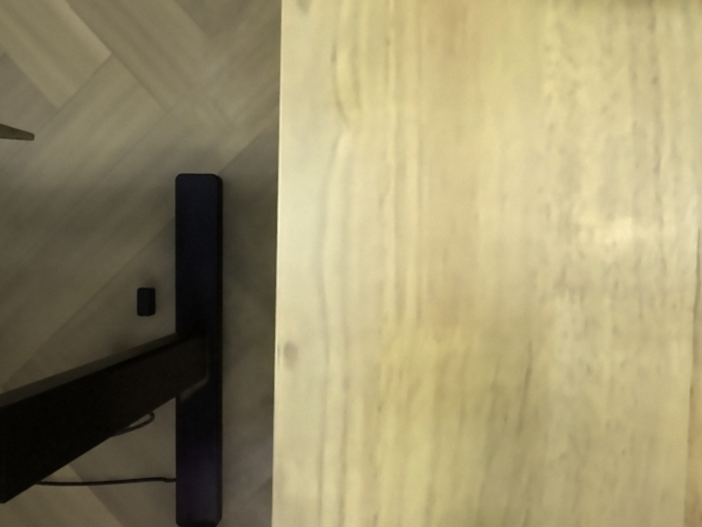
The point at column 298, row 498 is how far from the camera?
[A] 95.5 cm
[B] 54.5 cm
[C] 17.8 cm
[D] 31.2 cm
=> [C] 17.8 cm
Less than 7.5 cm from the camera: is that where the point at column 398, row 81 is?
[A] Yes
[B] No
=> [B] No
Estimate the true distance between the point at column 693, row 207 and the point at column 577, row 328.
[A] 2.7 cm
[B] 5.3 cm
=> [B] 5.3 cm
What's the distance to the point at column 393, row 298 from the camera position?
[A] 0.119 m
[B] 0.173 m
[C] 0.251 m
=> [B] 0.173 m
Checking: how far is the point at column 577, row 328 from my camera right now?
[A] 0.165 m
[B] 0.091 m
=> [A] 0.165 m
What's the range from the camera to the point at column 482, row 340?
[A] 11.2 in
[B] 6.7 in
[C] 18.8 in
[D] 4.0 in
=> [B] 6.7 in
